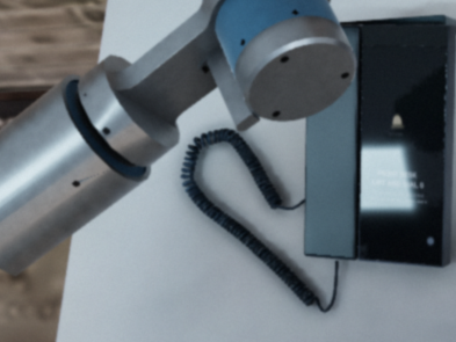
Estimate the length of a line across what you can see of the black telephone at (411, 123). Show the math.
Physical span: about 19.6 cm
Opposite edges: (404, 17), (422, 266)
Span in pixels = sqrt((422 - 404)^2 + (266 - 17)^2) = 250 px
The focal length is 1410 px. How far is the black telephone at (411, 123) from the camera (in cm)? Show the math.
Distance = focal length * physical span / span in pixels = 1410 * 19.6 / 250 = 110.5 cm
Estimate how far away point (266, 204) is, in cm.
121.2
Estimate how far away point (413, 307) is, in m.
1.131
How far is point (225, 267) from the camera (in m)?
1.207
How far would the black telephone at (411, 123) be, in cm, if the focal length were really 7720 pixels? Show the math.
Distance = focal length * physical span / span in pixels = 7720 * 19.6 / 250 = 605.2 cm
